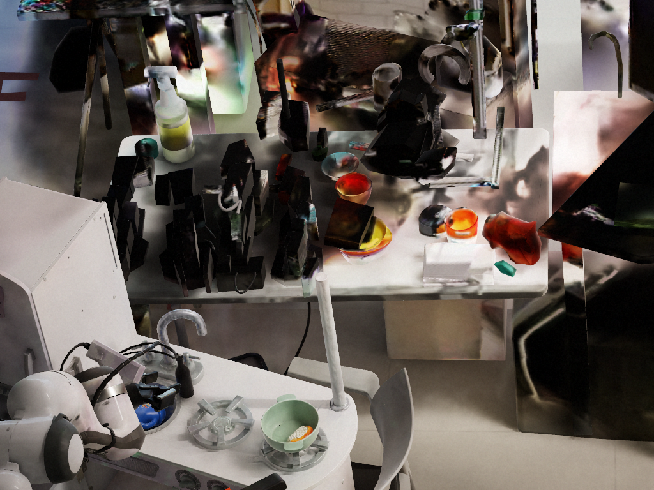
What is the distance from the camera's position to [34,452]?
338.3 cm

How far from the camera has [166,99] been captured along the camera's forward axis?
5.05m

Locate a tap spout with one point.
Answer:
[178, 312]

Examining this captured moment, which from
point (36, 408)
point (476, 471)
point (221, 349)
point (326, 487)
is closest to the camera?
point (36, 408)

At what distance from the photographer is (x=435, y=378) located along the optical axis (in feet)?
17.53

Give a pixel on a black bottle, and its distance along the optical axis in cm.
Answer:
[183,378], 411.7 cm

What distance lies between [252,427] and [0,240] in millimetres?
639

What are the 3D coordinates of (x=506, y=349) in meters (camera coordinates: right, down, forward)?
(0.488, 0.285, 5.400)

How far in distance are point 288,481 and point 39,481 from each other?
689 millimetres

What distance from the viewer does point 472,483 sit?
506.1 cm

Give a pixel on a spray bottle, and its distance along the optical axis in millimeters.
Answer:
[171, 131], 5093 millimeters

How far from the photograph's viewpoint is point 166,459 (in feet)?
13.23

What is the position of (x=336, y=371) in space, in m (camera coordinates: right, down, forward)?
(0.020, 0.256, 4.018)

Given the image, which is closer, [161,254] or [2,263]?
[2,263]

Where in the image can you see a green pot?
(283, 422)

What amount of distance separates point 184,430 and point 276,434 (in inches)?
8.21

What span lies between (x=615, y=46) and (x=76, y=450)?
7.358 ft

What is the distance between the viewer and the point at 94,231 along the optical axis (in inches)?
159.64

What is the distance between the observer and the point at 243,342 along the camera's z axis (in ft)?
18.09

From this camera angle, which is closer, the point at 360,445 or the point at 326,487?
the point at 326,487

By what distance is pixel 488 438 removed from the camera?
516.8cm
